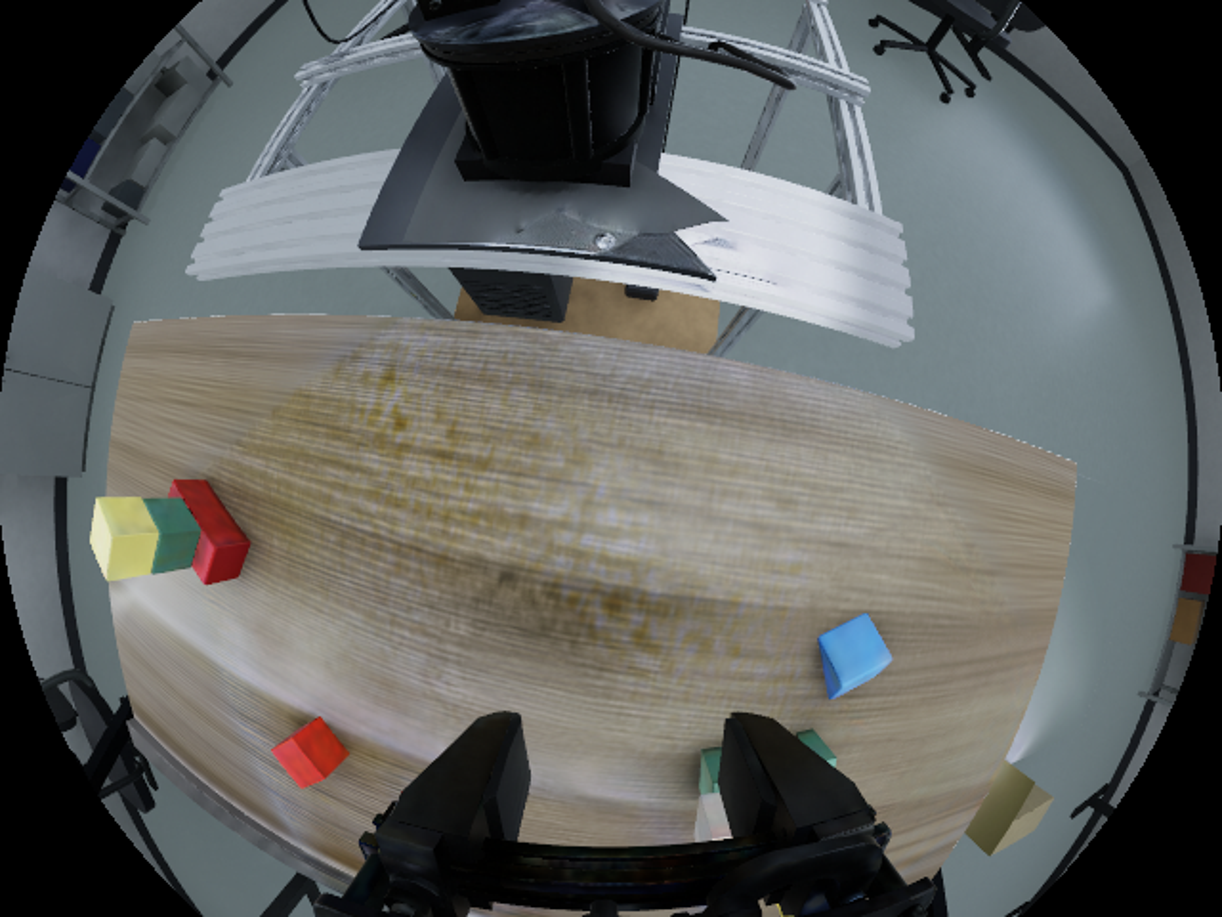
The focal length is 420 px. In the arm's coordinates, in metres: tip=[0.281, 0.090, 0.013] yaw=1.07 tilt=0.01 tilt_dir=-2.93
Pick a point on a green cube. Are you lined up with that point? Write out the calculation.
Green cube: at (174, 553)
Going straight down, the gripper lands at: (619, 642)
Offset right in the image ≈ -0.232 m
Offset up in the image ≈ 0.028 m
Image right, in the arm's axes = (cos(yaw), sin(yaw)) = (cos(1.07), sin(1.07)) = (0.480, 0.877)
Image up, in the arm's axes = (-sin(yaw), cos(yaw)) = (-0.877, 0.480)
Move = offset right * image right + offset up * image up = -0.232 * (0.480, 0.877) + 0.028 * (-0.877, 0.480) = (-0.136, -0.190) m
Goal = tip + move = (0.281, 0.090) + (-0.136, -0.190) = (0.145, -0.100) m
Length of the move = sqrt((-0.136)^2 + (-0.190)^2) = 0.234 m
Lined up (within 0.02 m)? 0.234 >= 0.02, so no
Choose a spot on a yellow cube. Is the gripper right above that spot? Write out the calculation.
Yellow cube: at (138, 541)
Going straight down, the gripper lands at: (619, 642)
Offset right in the image ≈ -0.227 m
Offset up in the image ≈ 0.038 m
Image right, in the arm's axes = (cos(yaw), sin(yaw)) = (cos(1.07), sin(1.07)) = (0.480, 0.877)
Image up, in the arm's axes = (-sin(yaw), cos(yaw)) = (-0.877, 0.480)
Move = offset right * image right + offset up * image up = -0.227 * (0.480, 0.877) + 0.038 * (-0.877, 0.480) = (-0.142, -0.181) m
Goal = tip + move = (0.281, 0.090) + (-0.142, -0.181) = (0.139, -0.091) m
Length of the move = sqrt((-0.142)^2 + (-0.181)^2) = 0.230 m
Lined up (within 0.02 m)? 0.230 >= 0.02, so no
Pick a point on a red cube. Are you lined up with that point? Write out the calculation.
Red cube: at (308, 757)
Going straight down, the gripper lands at: (619, 642)
Offset right in the image ≈ -0.165 m
Offset up in the image ≈ -0.080 m
Image right, in the arm's axes = (cos(yaw), sin(yaw)) = (cos(1.07), sin(1.07)) = (0.480, 0.877)
Image up, in the arm's axes = (-sin(yaw), cos(yaw)) = (-0.877, 0.480)
Move = offset right * image right + offset up * image up = -0.165 * (0.480, 0.877) + (-0.080) * (-0.877, 0.480) = (-0.009, -0.183) m
Goal = tip + move = (0.281, 0.090) + (-0.009, -0.183) = (0.272, -0.093) m
Length of the move = sqrt((-0.009)^2 + (-0.183)^2) = 0.183 m
Lined up (within 0.02 m)? 0.183 >= 0.02, so no
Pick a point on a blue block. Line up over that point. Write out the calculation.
Blue block: at (846, 652)
Going straight down, the gripper lands at: (619, 642)
Offset right in the image ≈ 0.107 m
Offset up in the image ≈ -0.011 m
Image right, in the arm's axes = (cos(yaw), sin(yaw)) = (cos(1.07), sin(1.07)) = (0.480, 0.877)
Image up, in the arm's axes = (-sin(yaw), cos(yaw)) = (-0.877, 0.480)
Move = offset right * image right + offset up * image up = 0.107 * (0.480, 0.877) + (-0.011) * (-0.877, 0.480) = (0.061, 0.089) m
Goal = tip + move = (0.281, 0.090) + (0.061, 0.089) = (0.342, 0.179) m
Length of the move = sqrt(0.061^2 + 0.089^2) = 0.108 m
Lined up to begin with (within 0.02 m)? 0.108 >= 0.02, so no
